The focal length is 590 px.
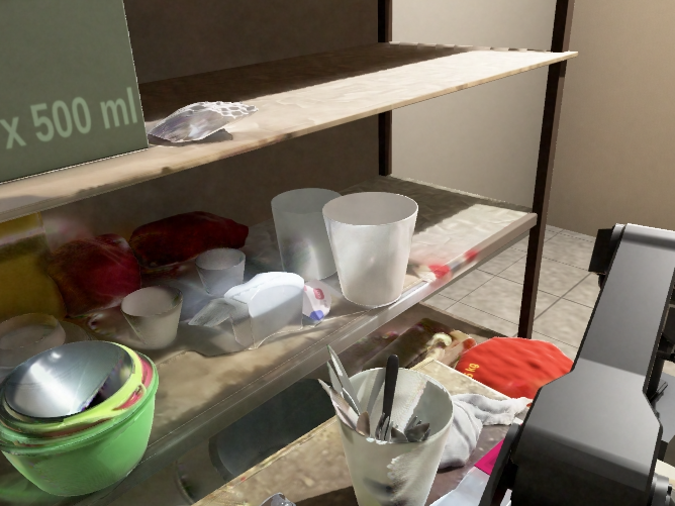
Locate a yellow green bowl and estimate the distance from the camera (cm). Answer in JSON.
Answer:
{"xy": [115, 403], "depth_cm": 75.3}

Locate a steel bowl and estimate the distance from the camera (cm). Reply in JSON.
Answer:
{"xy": [78, 384], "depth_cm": 87.7}

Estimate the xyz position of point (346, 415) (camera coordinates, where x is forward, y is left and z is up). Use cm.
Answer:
(51.9, -0.7, -14.3)

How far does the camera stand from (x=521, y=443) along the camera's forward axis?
30.0cm

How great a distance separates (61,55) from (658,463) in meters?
0.821

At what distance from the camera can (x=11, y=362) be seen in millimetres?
996

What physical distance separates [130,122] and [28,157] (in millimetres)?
133

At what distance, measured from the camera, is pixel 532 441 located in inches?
11.78

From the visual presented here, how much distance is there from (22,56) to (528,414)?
0.646m

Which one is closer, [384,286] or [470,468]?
[470,468]

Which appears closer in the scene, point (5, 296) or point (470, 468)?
point (470, 468)

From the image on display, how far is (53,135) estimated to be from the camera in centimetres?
70.1

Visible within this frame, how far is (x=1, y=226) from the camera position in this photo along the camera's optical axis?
1047mm

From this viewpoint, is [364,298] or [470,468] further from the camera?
[364,298]

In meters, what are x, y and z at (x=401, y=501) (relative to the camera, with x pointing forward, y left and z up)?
(0.554, -0.060, -0.233)

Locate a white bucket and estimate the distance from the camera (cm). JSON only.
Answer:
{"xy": [363, 269], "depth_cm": 115.7}

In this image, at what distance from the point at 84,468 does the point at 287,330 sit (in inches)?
18.56

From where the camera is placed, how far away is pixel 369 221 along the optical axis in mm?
1286

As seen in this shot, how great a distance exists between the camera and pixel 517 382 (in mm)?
1336

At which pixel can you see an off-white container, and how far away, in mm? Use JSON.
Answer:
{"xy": [152, 307], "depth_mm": 1146}

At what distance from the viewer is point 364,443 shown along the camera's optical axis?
0.520 m
